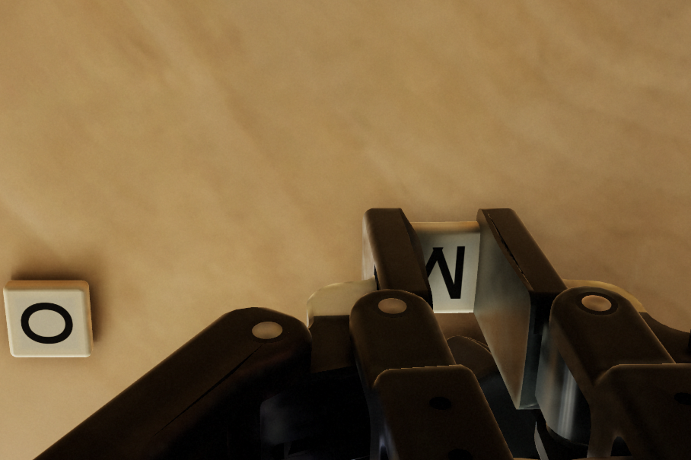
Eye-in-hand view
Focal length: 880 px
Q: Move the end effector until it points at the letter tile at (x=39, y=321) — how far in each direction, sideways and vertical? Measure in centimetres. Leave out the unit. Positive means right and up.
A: [-8.5, -2.6]
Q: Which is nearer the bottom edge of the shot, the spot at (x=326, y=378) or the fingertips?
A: the spot at (x=326, y=378)
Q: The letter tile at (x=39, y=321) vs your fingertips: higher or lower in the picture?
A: lower
